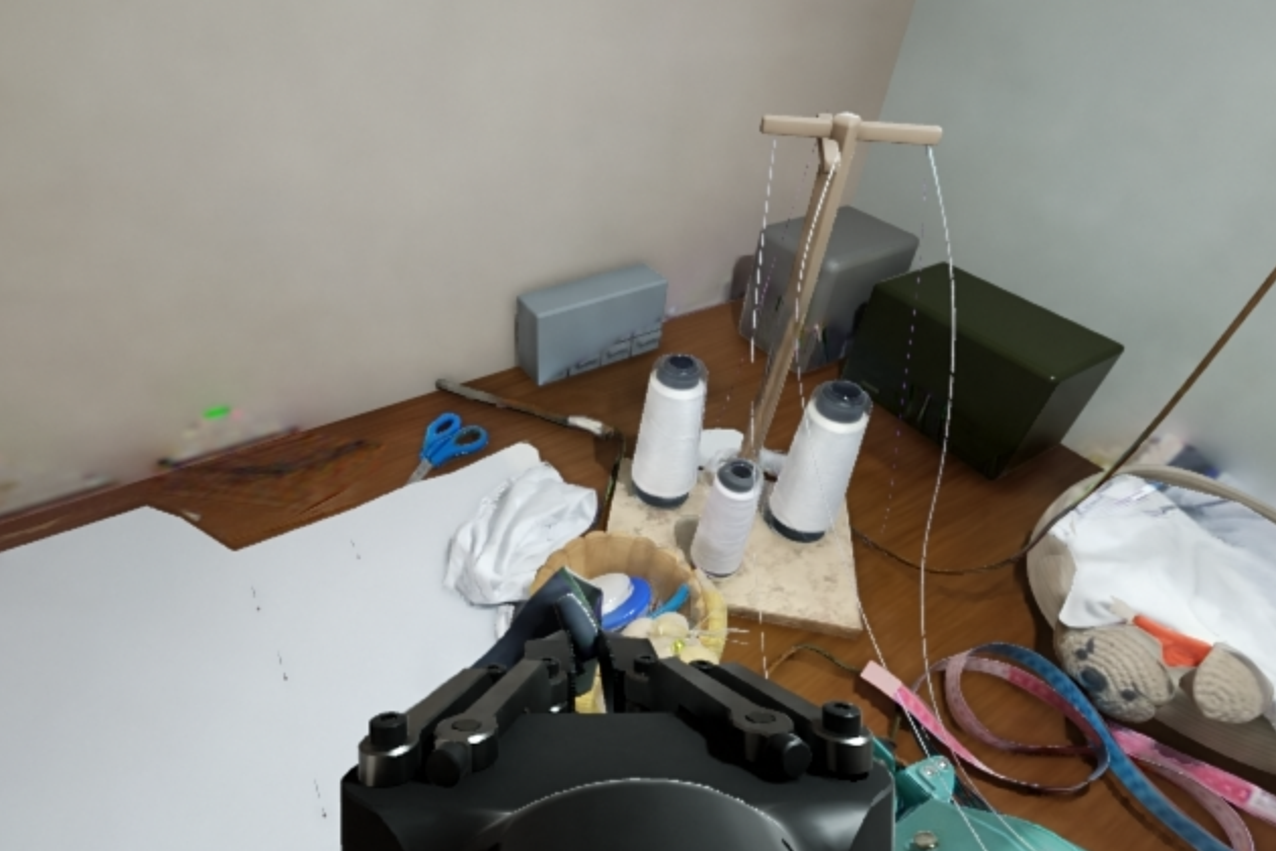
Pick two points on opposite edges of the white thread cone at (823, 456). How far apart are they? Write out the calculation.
Physical size ≈ 17.2 cm
Edge pixels: (790, 540), (853, 382)
Size in the image = √((853 − 790)² + (540 − 382)²) = 170 px
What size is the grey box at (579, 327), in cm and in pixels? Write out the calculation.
Physical size ≈ 21.0 cm
Edge pixels: (518, 343), (664, 305)
Size in the image = √((664 − 518)² + (343 − 305)²) = 151 px
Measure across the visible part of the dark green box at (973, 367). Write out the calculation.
Physical size ≈ 20.3 cm
Edge pixels: (935, 444), (1012, 291)
Size in the image = √((1012 − 935)² + (444 − 291)²) = 171 px
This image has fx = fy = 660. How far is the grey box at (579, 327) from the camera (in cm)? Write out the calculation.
Distance = focal length × physical size / size in the image = 660 × 21.0 / 151 = 91.8 cm
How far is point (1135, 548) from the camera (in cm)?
56.0
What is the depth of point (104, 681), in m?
0.562
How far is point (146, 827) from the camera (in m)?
0.479
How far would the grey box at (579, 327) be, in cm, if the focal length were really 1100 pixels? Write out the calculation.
Distance = focal length × physical size / size in the image = 1100 × 21.0 / 151 = 153.0 cm
